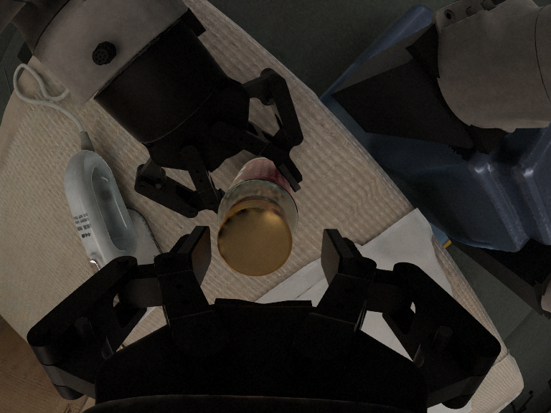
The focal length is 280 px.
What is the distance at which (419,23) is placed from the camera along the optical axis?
0.628m

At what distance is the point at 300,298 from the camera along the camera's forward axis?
0.351 meters

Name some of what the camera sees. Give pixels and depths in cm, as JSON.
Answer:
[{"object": "white power cord", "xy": [70, 115], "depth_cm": 24.2}, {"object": "white garment steamer", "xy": [107, 222], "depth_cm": 28.5}]

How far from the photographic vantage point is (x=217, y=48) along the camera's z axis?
0.266m

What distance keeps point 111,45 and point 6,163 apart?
1.253 feet

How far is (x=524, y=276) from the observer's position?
41.6 cm

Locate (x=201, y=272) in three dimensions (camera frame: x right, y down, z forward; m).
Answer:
(-0.036, 0.032, 0.133)

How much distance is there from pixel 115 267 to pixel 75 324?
36mm

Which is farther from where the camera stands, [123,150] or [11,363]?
[11,363]

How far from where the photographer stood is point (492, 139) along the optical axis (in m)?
0.281

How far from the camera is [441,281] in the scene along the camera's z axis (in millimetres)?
354

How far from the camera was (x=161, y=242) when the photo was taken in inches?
12.92

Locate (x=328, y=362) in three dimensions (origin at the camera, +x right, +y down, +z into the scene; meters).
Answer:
(0.011, 0.032, 0.052)

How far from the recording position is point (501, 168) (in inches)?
13.11

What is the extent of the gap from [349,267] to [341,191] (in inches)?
8.61

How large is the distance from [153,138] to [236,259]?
0.086m

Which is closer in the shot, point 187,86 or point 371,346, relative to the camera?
point 371,346

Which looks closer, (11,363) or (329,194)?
(329,194)
